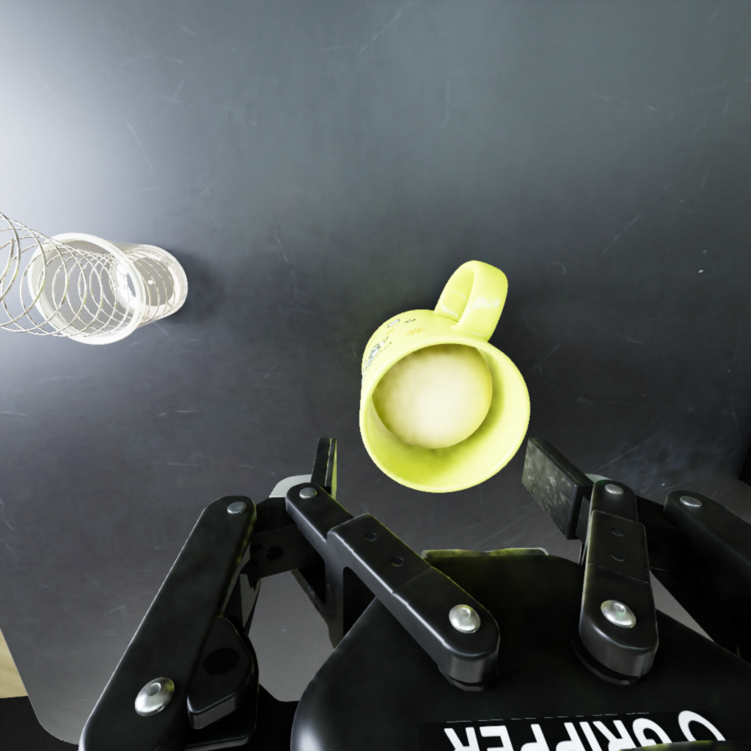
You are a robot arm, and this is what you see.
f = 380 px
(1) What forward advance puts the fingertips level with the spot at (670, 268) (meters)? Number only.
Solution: 0.115
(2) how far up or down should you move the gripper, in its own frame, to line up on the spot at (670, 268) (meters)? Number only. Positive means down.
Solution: -0.074
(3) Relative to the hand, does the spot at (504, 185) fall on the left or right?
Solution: right
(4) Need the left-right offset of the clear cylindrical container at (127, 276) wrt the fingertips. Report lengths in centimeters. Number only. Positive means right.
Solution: -18.1
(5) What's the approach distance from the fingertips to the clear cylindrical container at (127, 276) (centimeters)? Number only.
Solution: 11.9
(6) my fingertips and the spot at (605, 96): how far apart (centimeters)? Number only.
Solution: 24.3
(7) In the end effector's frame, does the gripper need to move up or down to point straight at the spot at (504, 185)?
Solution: up
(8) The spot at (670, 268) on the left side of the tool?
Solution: no
